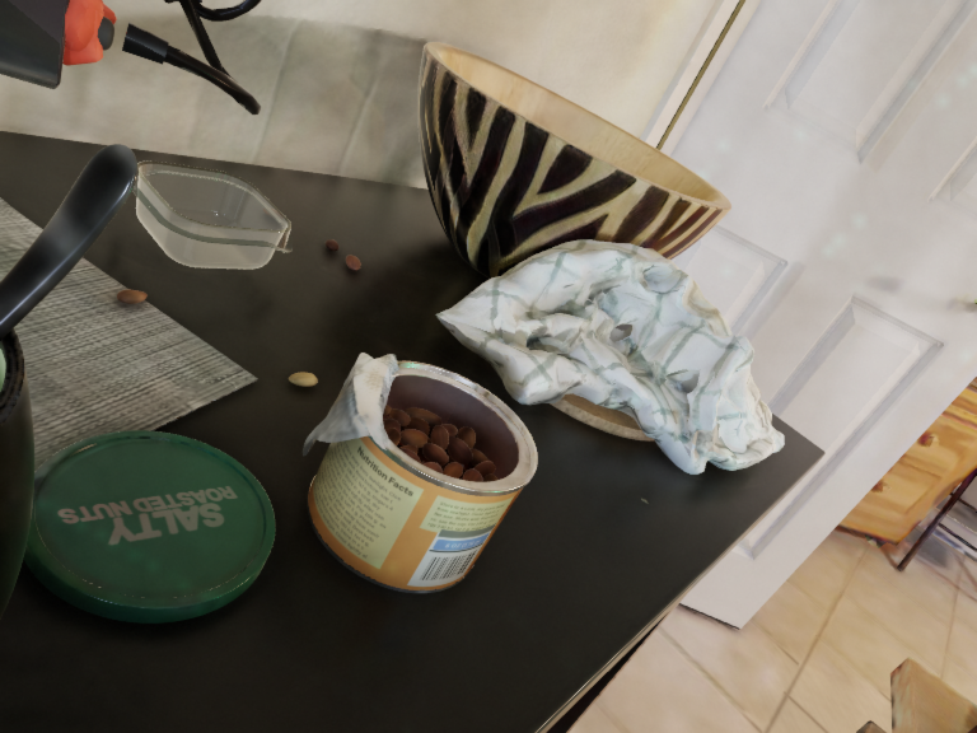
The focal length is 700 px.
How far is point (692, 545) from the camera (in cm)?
43.0
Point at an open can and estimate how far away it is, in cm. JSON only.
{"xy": [392, 521], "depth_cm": 27.7}
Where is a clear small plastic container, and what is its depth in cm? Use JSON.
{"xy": [223, 214], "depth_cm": 49.7}
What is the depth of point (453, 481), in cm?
27.2
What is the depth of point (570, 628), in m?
0.32
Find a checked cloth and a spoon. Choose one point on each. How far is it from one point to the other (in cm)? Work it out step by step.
Checked cloth: at (704, 400), depth ~ 47.8 cm
Spoon: at (101, 177), depth ~ 15.0 cm
Difference in the image plane ~ 23.8 cm
Depth difference = 47.8 - 15.0 = 32.8 cm
Total distance = sqrt(difference in the image plane**2 + depth difference**2) = sqrt(23.8**2 + 32.8**2) = 40.5 cm
